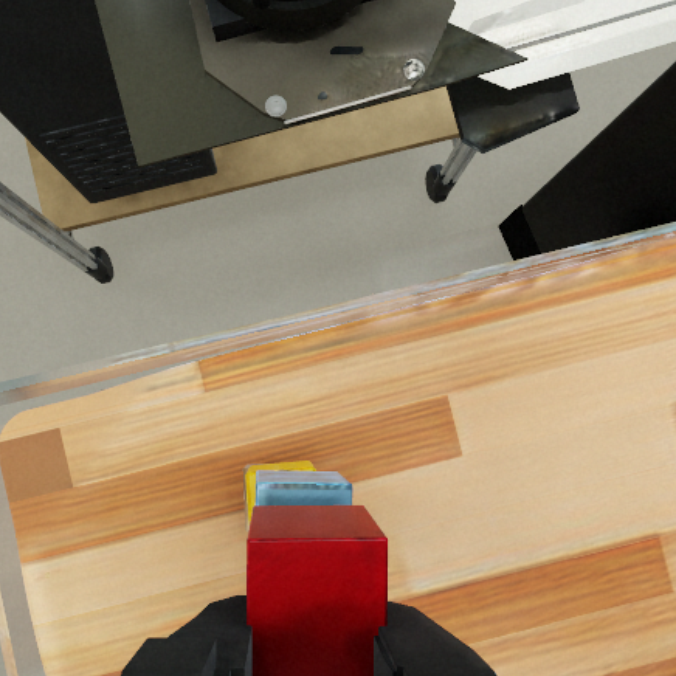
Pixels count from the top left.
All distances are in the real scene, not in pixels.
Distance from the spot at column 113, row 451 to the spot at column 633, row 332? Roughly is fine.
Roughly 10in.
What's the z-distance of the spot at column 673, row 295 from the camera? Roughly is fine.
Roughly 11in.
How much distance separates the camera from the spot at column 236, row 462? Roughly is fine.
Roughly 10in.
